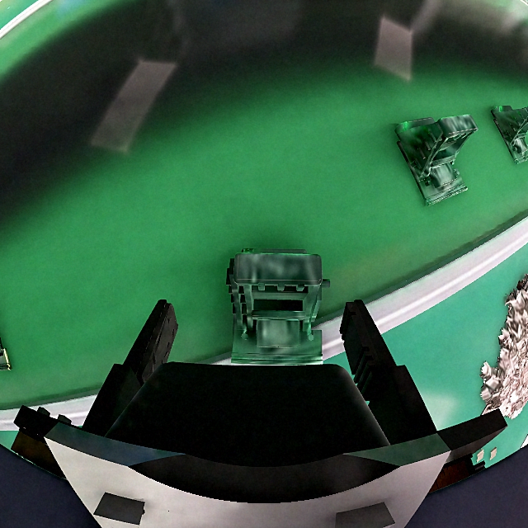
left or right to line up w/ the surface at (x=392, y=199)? Right.
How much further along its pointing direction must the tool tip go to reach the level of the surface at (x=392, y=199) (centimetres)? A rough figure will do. 11 centimetres.
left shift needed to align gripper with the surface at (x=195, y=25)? Yes.
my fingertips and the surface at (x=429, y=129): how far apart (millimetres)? 174 millimetres.
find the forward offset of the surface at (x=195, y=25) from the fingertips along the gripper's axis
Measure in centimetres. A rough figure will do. 21 centimetres.
